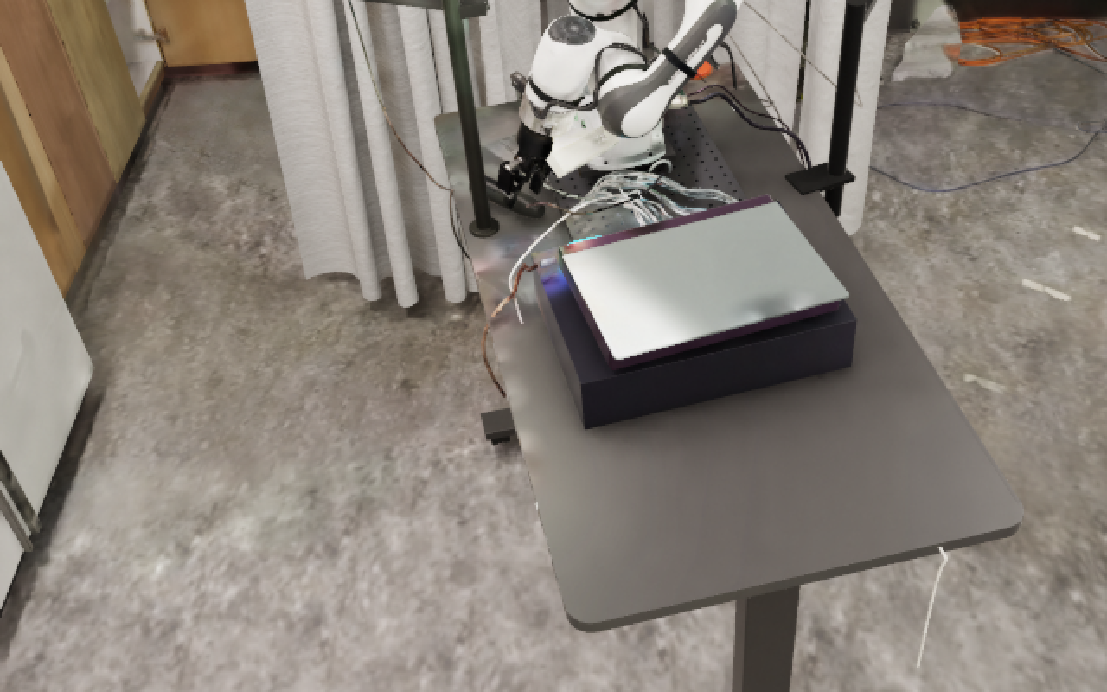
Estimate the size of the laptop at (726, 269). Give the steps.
Actual size ≈ 34.6 cm
Endpoints: (581, 309), (810, 247)
Apparent size = √((810 - 581)² + (309 - 247)²) = 237 px
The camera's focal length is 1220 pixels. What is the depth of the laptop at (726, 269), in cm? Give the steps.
Distance from the camera = focal length · actual size / apparent size = 1220 · 34.6 / 237 = 178.1 cm
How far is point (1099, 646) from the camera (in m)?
2.381
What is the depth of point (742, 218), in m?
1.818
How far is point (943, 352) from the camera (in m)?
2.983
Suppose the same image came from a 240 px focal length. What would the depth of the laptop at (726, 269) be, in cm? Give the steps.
Distance from the camera = focal length · actual size / apparent size = 240 · 34.6 / 237 = 35.0 cm
